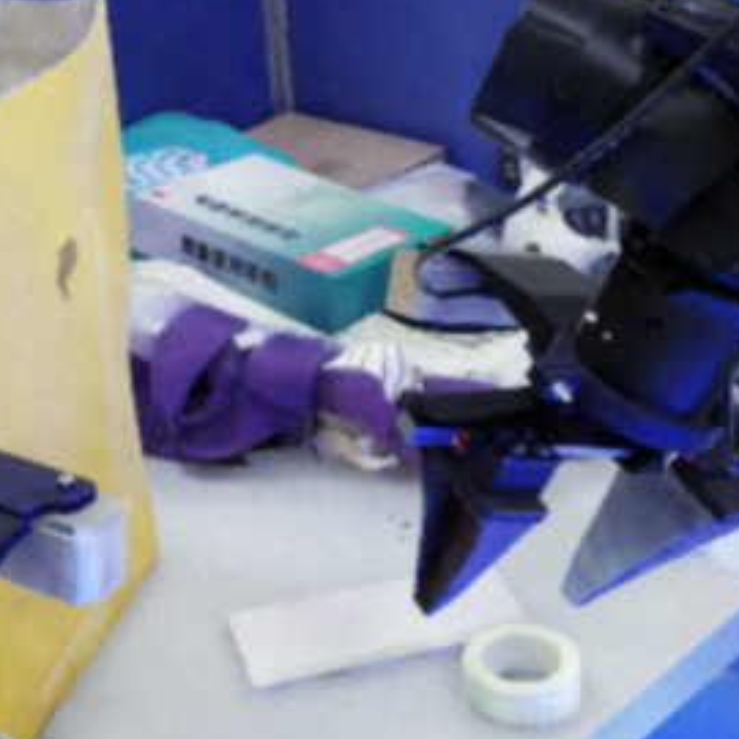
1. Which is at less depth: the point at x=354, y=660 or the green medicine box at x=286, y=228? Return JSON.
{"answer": "point at x=354, y=660"}
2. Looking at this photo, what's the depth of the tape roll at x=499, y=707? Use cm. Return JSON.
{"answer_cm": 62.7}
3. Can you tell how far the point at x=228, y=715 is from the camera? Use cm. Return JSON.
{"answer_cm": 64.6}
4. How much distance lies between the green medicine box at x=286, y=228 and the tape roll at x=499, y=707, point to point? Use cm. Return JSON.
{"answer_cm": 31.1}
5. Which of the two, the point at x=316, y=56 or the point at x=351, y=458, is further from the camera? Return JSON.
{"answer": "point at x=316, y=56"}
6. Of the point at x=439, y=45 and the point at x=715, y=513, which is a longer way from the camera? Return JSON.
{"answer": "point at x=439, y=45"}
